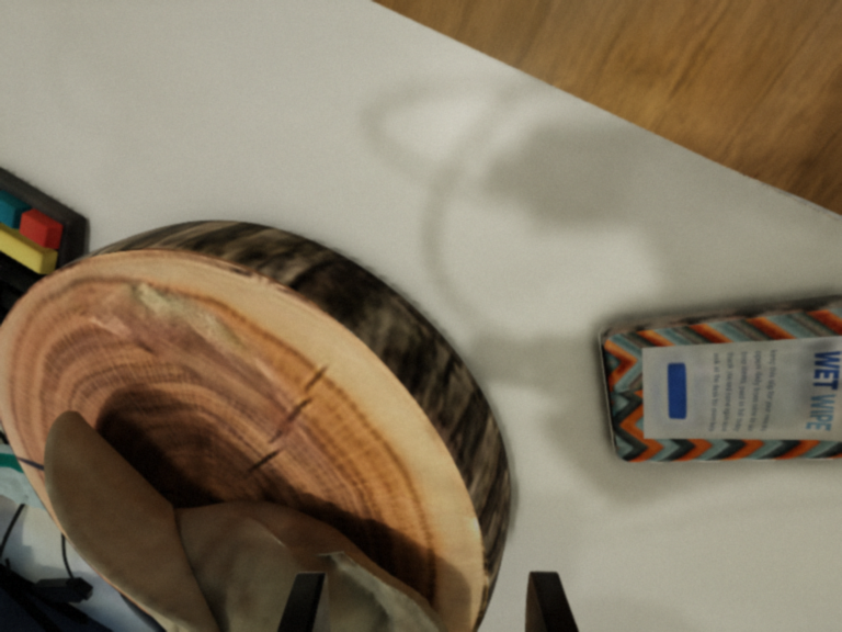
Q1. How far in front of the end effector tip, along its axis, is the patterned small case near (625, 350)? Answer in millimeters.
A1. It's 106 mm.

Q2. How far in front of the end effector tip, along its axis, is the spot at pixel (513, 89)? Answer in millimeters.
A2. It's 119 mm.

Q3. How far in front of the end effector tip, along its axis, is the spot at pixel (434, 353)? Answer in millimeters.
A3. It's 119 mm.

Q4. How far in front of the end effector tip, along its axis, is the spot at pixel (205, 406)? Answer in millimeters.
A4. It's 112 mm.

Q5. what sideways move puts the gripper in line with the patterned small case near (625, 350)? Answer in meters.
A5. For the patterned small case near (625, 350): 0.097 m right.

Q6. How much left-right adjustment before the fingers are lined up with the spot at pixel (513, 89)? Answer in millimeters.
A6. Just about 39 mm right.

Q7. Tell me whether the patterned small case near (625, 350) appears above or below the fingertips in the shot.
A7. In the shot, the patterned small case near (625, 350) is above the fingertips.

